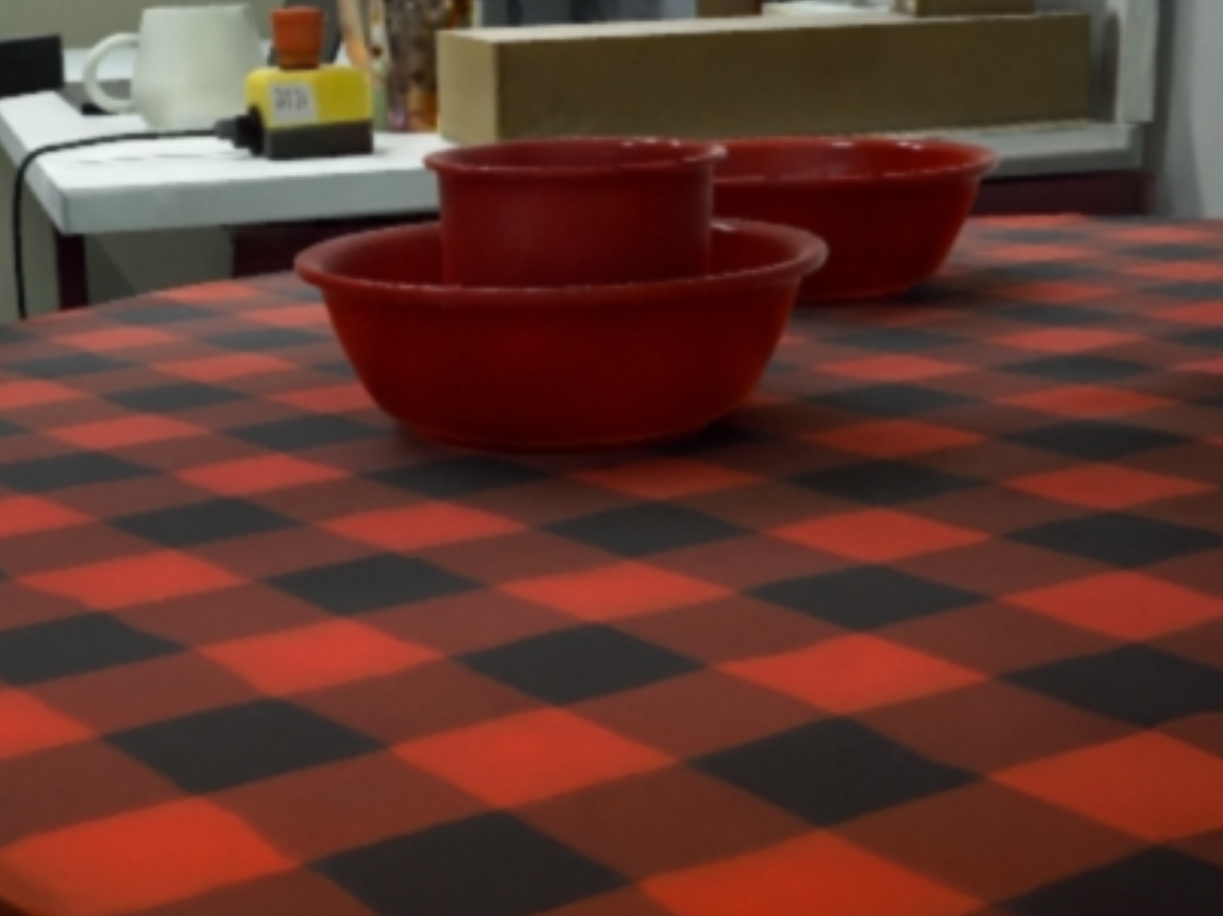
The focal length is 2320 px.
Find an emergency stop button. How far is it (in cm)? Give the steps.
Position in the image: (289, 125)
Endpoints: (292, 9), (292, 159)
Size in the image = 159 - 9 = 150 px
True size ≈ 10.5 cm
Distance from the camera = focal length × true size / size in the image = 2320 × 10.5 / 150 = 162.4 cm
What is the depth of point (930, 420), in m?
0.71
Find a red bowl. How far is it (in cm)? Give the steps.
Position in the image: (411, 335)
Endpoints: (340, 340), (782, 335)
Size in the image = √((782 - 340)² + (340 - 335)²) = 442 px
True size ≈ 13.1 cm
Distance from the camera = focal length × true size / size in the image = 2320 × 13.1 / 442 = 68.8 cm
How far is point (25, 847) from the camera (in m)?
0.41
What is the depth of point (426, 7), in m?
1.76
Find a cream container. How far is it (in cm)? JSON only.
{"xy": [213, 68], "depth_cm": 185.0}
